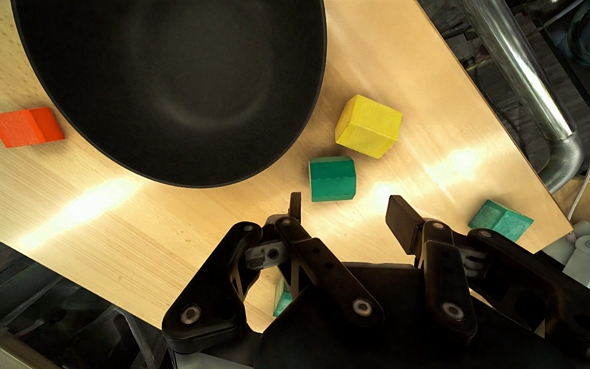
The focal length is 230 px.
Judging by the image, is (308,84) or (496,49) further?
(496,49)

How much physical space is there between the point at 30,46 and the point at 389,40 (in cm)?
23.4

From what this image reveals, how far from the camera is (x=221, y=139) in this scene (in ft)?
0.66

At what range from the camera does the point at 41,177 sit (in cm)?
22.8

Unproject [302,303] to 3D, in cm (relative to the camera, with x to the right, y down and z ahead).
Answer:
(0.2, 3.8, 7.3)

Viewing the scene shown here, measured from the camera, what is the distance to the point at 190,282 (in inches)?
2.96

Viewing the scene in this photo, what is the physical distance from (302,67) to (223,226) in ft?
0.57

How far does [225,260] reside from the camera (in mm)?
86

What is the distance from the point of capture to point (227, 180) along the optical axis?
160 mm

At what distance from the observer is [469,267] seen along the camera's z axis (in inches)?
4.28

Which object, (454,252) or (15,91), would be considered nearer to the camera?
(454,252)

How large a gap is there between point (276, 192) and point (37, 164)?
0.23 metres

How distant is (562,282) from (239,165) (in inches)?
6.77

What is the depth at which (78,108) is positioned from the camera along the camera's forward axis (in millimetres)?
149

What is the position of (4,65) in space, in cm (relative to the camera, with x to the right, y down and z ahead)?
(-24.1, -9.9, 19.1)

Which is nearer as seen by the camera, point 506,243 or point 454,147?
point 506,243

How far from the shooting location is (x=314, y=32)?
0.452ft

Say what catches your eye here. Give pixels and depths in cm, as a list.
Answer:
- green block (333, 184): 18.9 cm
- cable (579, 192): 33.0 cm
- red block (15, 130): 19.1 cm
- yellow block (354, 130): 17.4 cm
